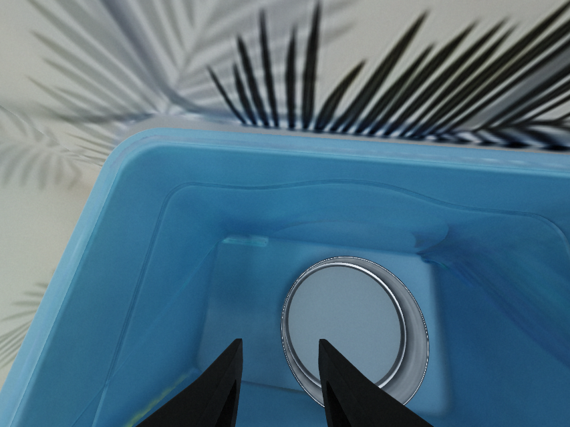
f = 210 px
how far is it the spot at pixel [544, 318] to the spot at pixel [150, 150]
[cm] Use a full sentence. The vector from the spot at pixel [544, 318] to the spot at pixel [150, 150] has a length of 30.4 centimeters.
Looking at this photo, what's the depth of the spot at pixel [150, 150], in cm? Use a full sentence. The estimated depth of the spot at pixel [150, 150] from the camera is 13.4 centimeters.
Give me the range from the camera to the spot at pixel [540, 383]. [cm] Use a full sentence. The depth of the spot at pixel [540, 383] is 16.0 centimeters.
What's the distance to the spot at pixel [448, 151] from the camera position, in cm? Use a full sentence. The range from the camera to the spot at pixel [448, 151] is 12.5 centimeters.
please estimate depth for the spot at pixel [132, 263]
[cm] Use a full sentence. In this image, the depth of the spot at pixel [132, 263] is roughly 14.0 centimeters.
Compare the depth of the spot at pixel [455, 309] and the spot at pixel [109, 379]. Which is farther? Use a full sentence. Of the spot at pixel [455, 309] and the spot at pixel [109, 379], the one with the larger depth is the spot at pixel [455, 309].
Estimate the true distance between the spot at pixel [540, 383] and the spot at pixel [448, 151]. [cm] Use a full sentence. A string stretched from the spot at pixel [540, 383] to the spot at pixel [448, 151] would measure 18.5 centimeters.
